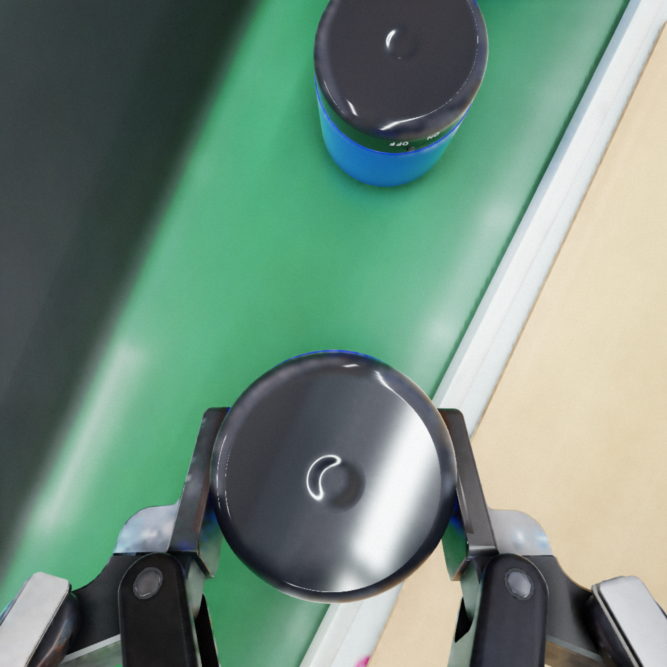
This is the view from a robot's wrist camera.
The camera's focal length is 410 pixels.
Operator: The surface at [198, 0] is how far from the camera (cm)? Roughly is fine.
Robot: 19cm
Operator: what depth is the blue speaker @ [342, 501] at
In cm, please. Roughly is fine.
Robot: 9cm
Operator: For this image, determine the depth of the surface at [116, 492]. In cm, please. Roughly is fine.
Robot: 20cm
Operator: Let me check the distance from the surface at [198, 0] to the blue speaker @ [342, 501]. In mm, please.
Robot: 221mm
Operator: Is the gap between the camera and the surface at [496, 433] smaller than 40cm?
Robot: Yes
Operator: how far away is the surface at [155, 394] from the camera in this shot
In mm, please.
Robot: 197mm
